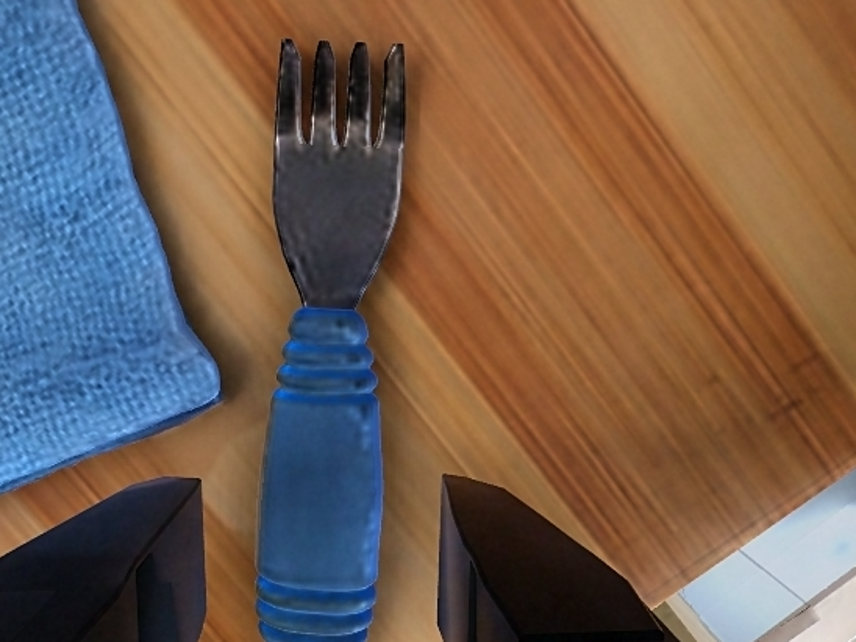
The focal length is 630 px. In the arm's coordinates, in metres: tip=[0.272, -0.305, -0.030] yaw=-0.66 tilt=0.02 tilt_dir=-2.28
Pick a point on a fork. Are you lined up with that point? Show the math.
Fork: pixel (333, 185)
Going straight down, the gripper lands at: (327, 501)
Gap right in the picture ≈ 0.001 m
Gap up in the picture ≈ 0.060 m
Picture right, in the arm's axes = (cos(yaw), sin(yaw)) = (cos(-0.66), sin(-0.66)) = (0.790, -0.613)
Picture up, in the arm's axes = (-sin(yaw), cos(yaw)) = (0.613, 0.790)
Move = gap right · picture right + gap up · picture up = 0.001 · (0.790, -0.613) + 0.060 · (0.613, 0.790) = (0.038, 0.047) m
New position = tip + move = (0.272, -0.305) + (0.038, 0.047) = (0.310, -0.258) m
Distance to move = √(0.038² + 0.047²) = 0.060 m
Lined up (within 0.02 m)? 0.060 ≥ 0.02, so no
